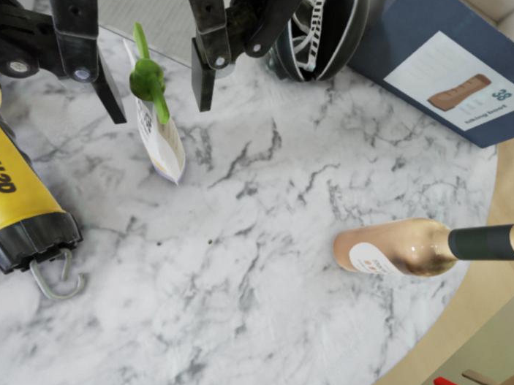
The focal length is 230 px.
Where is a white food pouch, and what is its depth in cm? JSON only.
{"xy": [153, 84], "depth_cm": 12.8}
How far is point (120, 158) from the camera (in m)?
0.234
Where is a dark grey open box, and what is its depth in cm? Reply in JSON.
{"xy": [488, 77], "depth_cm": 27.8}
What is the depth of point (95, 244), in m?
0.213
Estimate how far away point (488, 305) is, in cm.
120.9
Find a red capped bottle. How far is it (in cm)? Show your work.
Pixel: (444, 245)
Opposite edges: (436, 220), (436, 275)
Apparent size = 275 − 220 = 55 px
Actual size ≈ 4.1 cm
Depth = focal length × actual size ÷ apparent size = 230 × 4.1 ÷ 55 = 17.1 cm
